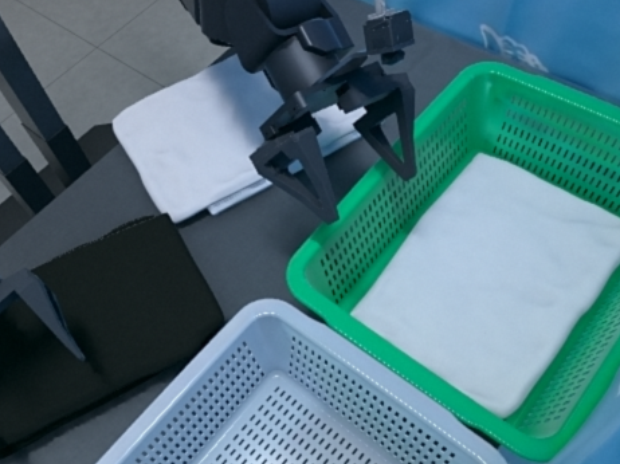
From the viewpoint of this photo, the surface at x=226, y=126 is 73.2 cm away.
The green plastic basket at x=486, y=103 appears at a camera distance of 66.6 cm.
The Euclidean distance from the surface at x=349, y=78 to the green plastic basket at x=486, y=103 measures 25.6 cm.
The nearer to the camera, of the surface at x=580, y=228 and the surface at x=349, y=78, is the surface at x=349, y=78.
